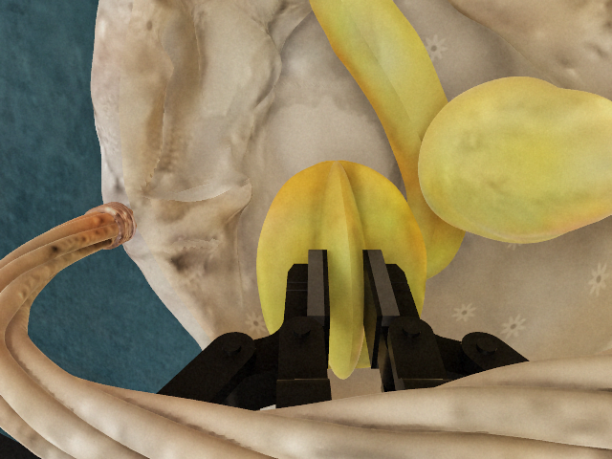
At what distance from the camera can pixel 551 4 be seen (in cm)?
13.3

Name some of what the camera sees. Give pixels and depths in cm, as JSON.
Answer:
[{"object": "yellow fruit", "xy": [486, 138], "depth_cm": 14.4}]

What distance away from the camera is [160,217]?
0.564 ft

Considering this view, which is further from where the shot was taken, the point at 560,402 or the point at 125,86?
the point at 125,86

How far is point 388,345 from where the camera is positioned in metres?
0.12

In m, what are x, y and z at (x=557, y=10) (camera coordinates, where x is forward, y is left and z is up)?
(0.133, -0.076, 0.066)

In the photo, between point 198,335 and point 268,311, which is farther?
point 198,335

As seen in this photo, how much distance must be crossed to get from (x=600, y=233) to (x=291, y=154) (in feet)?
0.52

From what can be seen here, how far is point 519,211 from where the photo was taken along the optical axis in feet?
0.46

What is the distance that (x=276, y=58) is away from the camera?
22.4 centimetres

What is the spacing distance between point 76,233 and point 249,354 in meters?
0.07

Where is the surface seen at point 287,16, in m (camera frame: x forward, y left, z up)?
(0.213, 0.009, 0.104)

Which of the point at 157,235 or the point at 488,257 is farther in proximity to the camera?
the point at 488,257

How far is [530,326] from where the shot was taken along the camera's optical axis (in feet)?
0.60

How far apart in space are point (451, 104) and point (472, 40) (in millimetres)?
71

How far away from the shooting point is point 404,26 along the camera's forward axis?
184mm

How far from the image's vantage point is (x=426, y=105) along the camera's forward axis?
0.640 feet

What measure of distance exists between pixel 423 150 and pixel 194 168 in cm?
9.8
